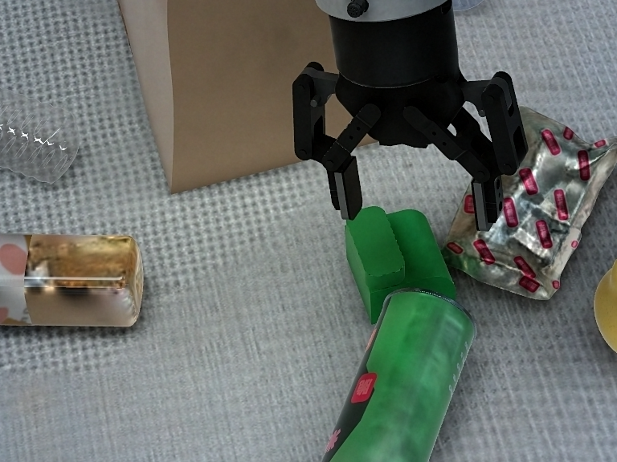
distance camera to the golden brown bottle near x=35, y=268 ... 139 centimetres
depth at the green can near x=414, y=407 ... 130 centimetres
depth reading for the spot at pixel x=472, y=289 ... 143 centimetres
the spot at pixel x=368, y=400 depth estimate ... 130 centimetres
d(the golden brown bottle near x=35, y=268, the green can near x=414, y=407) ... 29 centimetres
